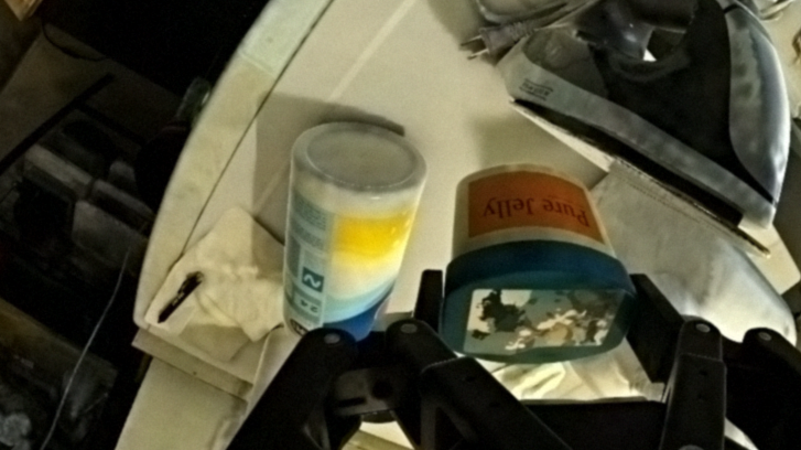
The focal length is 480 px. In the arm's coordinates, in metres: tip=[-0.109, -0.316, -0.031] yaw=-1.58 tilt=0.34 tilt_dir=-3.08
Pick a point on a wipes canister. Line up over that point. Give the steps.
Wipes canister: at (372, 170)
Where the gripper would land: (513, 196)
Gap right in the image ≈ -0.084 m
Gap up in the image ≈ -0.068 m, ignoring height (the point only appears above the landing spot because of the viewpoint)
Image right, in the arm's axes = (cos(yaw), sin(yaw)) = (cos(-1.58), sin(-1.58)) = (-0.009, -1.000)
Image up, in the arm's axes = (-sin(yaw), cos(yaw)) = (1.000, -0.009)
Move = gap right × image right + gap up × image up = -0.084 × (-0.009, -1.000) + (-0.068) × (1.000, -0.009) = (-0.067, 0.085) m
Goal = tip + move = (-0.109, -0.316) + (-0.067, 0.085) = (-0.176, -0.231) m
Length of the move = √((-0.067)² + 0.085²) = 0.108 m
Lined up before the move (within 0.02 m)? 0.108 ≥ 0.02, so no
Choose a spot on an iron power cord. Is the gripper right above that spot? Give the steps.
Iron power cord: at (511, 18)
Where the gripper would land: (513, 196)
Gap right in the image ≈ 0.022 m
Gap up in the image ≈ 0.035 m
Image right, in the arm's axes = (cos(yaw), sin(yaw)) = (cos(-1.58), sin(-1.58)) = (-0.009, -1.000)
Image up, in the arm's axes = (-sin(yaw), cos(yaw)) = (1.000, -0.009)
Move = gap right × image right + gap up × image up = 0.022 × (-0.009, -1.000) + 0.035 × (1.000, -0.009) = (0.035, -0.022) m
Goal = tip + move = (-0.109, -0.316) + (0.035, -0.022) = (-0.074, -0.338) m
Length of the move = √(0.035² + (-0.022)²) = 0.041 m
Lined up (within 0.02 m)? 0.041 ≥ 0.02, so no
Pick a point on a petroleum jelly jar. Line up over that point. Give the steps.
Petroleum jelly jar: at (567, 204)
Where the gripper would land: (513, 196)
Gap right in the image ≈ 0.015 m
Gap up in the image ≈ 0.021 m
Image right, in the arm's axes = (cos(yaw), sin(yaw)) = (cos(-1.58), sin(-1.58)) = (-0.009, -1.000)
Image up, in the arm's axes = (-sin(yaw), cos(yaw)) = (1.000, -0.009)
Move = gap right × image right + gap up × image up = 0.015 × (-0.009, -1.000) + 0.021 × (1.000, -0.009) = (0.021, -0.015) m
Goal = tip + move = (-0.109, -0.316) + (0.021, -0.015) = (-0.088, -0.331) m
Length of the move = √(0.021² + (-0.015)²) = 0.026 m
Lined up before the move (within 0.02 m)? 0.026 ≥ 0.02, so no
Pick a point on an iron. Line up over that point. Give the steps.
Iron: at (594, 88)
Where the gripper would land: (513, 196)
Gap right in the image ≈ 0.047 m
Gap up in the image ≈ 0.033 m
Image right, in the arm's axes = (cos(yaw), sin(yaw)) = (cos(-1.58), sin(-1.58)) = (-0.009, -1.000)
Image up, in the arm's axes = (-sin(yaw), cos(yaw)) = (1.000, -0.009)
Move = gap right × image right + gap up × image up = 0.047 × (-0.009, -1.000) + 0.033 × (1.000, -0.009) = (0.033, -0.047) m
Goal = tip + move = (-0.109, -0.316) + (0.033, -0.047) = (-0.076, -0.363) m
Length of the move = √(0.033² + (-0.047)²) = 0.057 m
Lined up before the move (within 0.02 m)? 0.057 ≥ 0.02, so no
